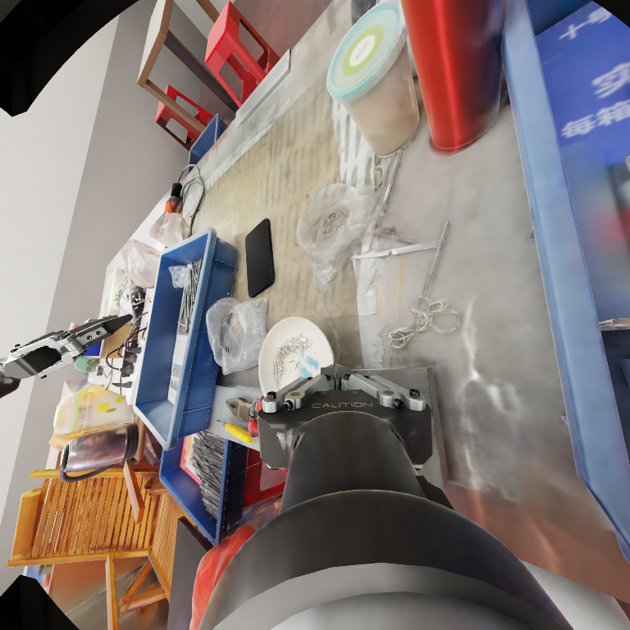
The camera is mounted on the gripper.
Query: From where the camera is, is the surface at 476,104 the more distant one compared to the phone at 259,257? (yes/no)
Result: no
Query: The white plate at 280,331 and the blue bin at 230,514: which is further from the camera? Use a full sentence.
Result: Between the white plate at 280,331 and the blue bin at 230,514, the object deeper in the scene is the blue bin.
Query: What is the depth value of the wooden chair at 30,518? (in mm) Use a full sentence.
Result: The wooden chair at 30,518 appears at a camera distance of 1085 mm.
Query: How far is the surface at 290,297 from me, looking through this camera? (in mm) Use a full sentence.
Result: The distance between the camera and the surface at 290,297 comes out to 371 mm.
Query: Guess how far the surface at 481,333 is from the lens. (in mm) Use a full sentence.
Result: From where the picture was taken, the surface at 481,333 is about 205 mm away.
Query: Check whether the distance from the camera to the surface at 69,473 is below 800 mm. (yes/no)
Result: no
Query: Okay, the surface at 590,583 versus the surface at 413,61: which one's closer to the camera? Use a full sentence.
Result: In this photo, of the surface at 590,583 and the surface at 413,61, the one closer to the camera is the surface at 590,583.
Query: What's the range from the camera to the surface at 539,229? (in mm) Use a full sentence.
Result: The camera is separated from the surface at 539,229 by 135 mm.
